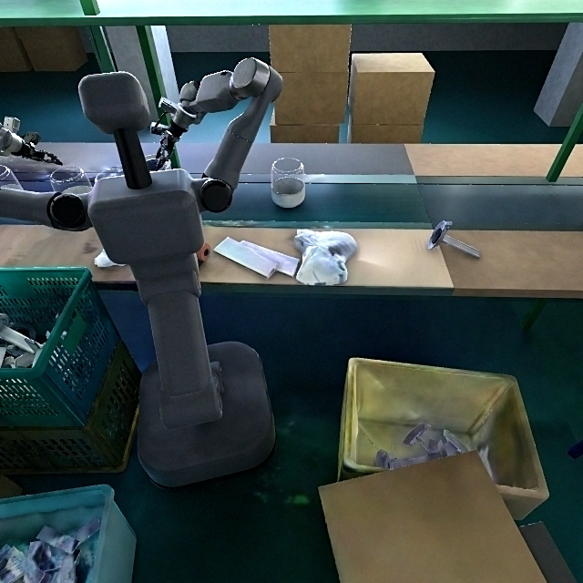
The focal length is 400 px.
**Question:** Determine whether the clear jar seen at (291, 190) is wider than 0.2 feet.
**Answer:** Yep.

**Question:** What's the camera depth reading for the clear jar seen at (291, 190)? [feet] Number only.
**Answer:** 6.2

**Question:** Measure longest side of the clear jar seen at (291, 190). [feet] Number only.
**Answer:** 0.8

